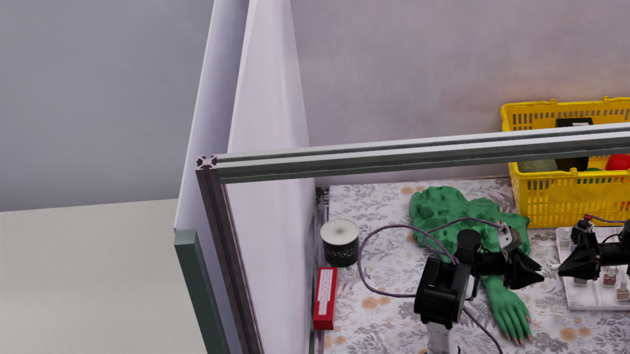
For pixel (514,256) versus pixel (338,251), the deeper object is pixel (338,251).
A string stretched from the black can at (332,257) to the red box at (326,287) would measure 0.11 metres.
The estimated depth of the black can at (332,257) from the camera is 2.25 metres.
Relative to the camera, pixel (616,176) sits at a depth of 2.14 metres.
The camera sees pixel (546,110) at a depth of 2.38 metres.
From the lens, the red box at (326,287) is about 2.16 metres away.
